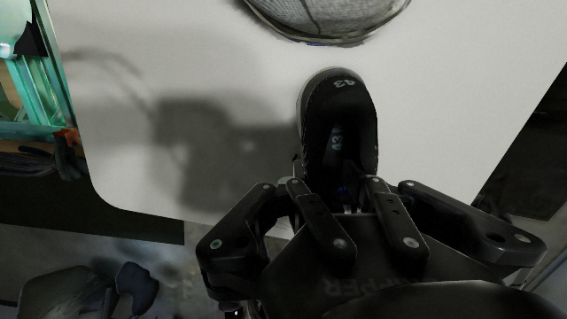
Operator: Work out where to send the fingers, relative to themselves, to reach the surface at [309, 128]. In m, please.
Robot: 0.010 m left / 0.034 m up / 0.019 m forward
Operator: Identify whether the surface at [509, 139] is left or right of the gripper in the image.
Robot: right
Operator: How far must the fingertips go to be at the surface at [218, 156]? In m, please.
Robot: around 0.175 m
Operator: how far ahead along the gripper direction is the surface at [509, 139]
In m, please.
Robot: around 0.087 m
